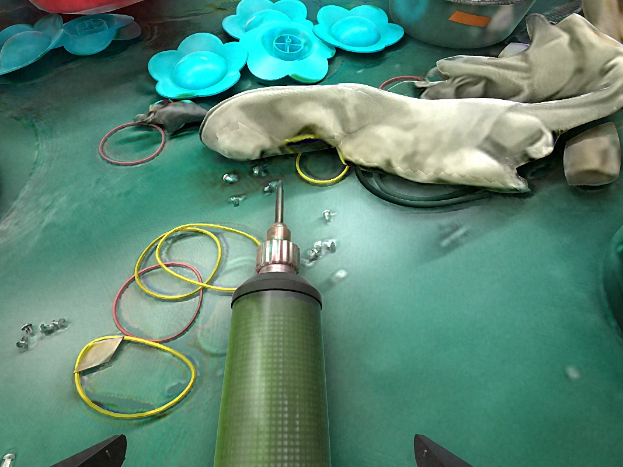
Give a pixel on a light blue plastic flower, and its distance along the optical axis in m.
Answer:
(222, 66), 0.284 m

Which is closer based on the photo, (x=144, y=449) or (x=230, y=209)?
(x=144, y=449)

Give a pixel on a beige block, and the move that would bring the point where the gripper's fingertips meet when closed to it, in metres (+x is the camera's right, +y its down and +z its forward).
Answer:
(594, 161), offset (0.175, -0.098, 0.116)

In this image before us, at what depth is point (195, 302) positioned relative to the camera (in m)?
0.19

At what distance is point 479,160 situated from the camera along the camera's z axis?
0.21 m

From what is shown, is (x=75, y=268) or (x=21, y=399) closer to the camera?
(x=21, y=399)

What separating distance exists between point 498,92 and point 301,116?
0.416 ft

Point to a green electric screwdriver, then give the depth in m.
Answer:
(289, 389), 0.129 m

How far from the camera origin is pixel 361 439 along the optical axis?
15.6 cm

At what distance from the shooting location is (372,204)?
225 millimetres

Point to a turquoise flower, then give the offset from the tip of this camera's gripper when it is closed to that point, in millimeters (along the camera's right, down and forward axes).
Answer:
(16, 43), offset (-218, -204, 182)

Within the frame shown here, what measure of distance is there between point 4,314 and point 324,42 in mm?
283

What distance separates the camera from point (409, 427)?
15.9cm

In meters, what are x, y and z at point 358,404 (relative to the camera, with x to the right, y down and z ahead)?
(0.021, 0.075, 0.163)

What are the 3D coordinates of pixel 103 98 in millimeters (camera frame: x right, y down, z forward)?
(-156, -101, 276)

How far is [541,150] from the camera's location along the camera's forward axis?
21.2 cm

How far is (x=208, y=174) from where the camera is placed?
235 millimetres

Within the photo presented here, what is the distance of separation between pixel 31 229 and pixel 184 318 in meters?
0.11

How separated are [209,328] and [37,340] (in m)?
0.08

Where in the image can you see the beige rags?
(570,80)

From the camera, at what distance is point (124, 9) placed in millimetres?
348

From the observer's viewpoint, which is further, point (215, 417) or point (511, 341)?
point (511, 341)
